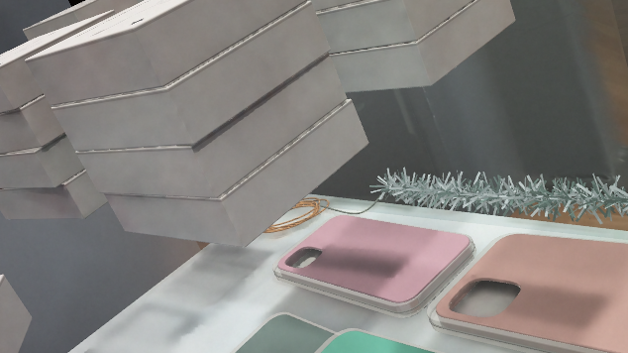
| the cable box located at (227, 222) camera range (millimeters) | 227 |
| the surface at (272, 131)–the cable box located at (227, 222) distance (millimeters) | 34 |
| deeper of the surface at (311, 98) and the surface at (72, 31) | surface at (72, 31) |
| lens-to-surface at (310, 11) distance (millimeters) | 247 |
